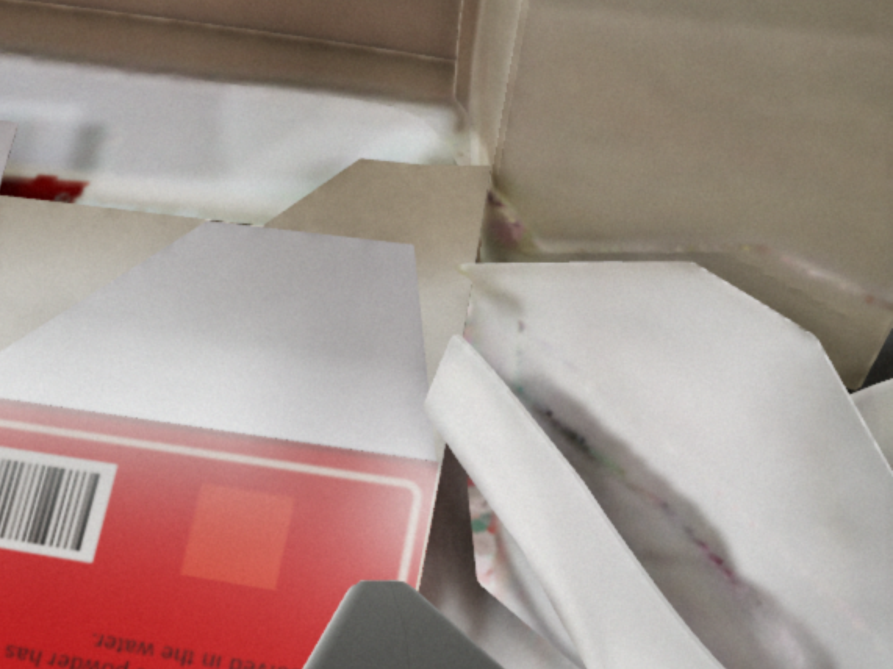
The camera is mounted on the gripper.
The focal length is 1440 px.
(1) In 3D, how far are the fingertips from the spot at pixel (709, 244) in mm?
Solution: 159 mm
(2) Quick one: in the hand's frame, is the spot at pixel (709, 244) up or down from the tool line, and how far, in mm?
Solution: 20 mm down
